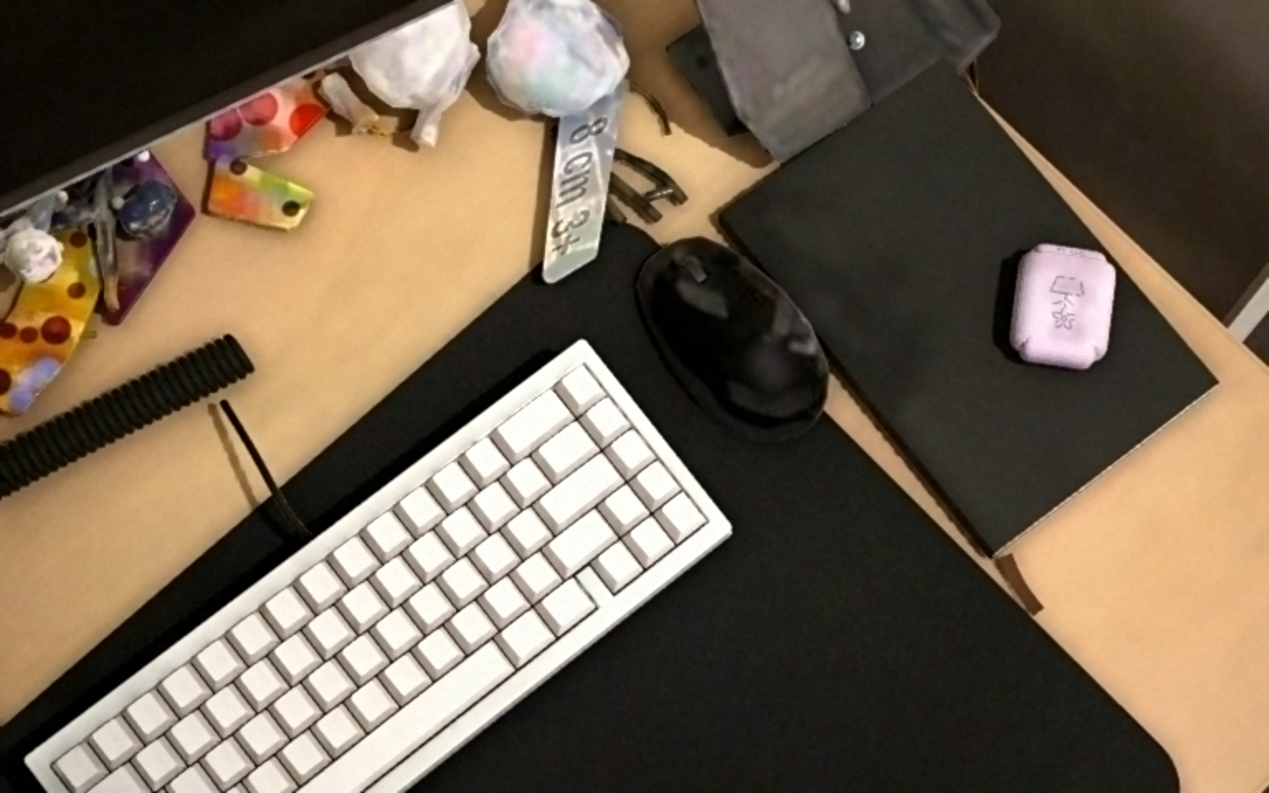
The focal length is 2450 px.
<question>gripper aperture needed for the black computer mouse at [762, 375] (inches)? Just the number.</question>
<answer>2.6</answer>
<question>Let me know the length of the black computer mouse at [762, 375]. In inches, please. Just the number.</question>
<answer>4.5</answer>
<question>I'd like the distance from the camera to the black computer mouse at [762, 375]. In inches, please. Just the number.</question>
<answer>45.9</answer>
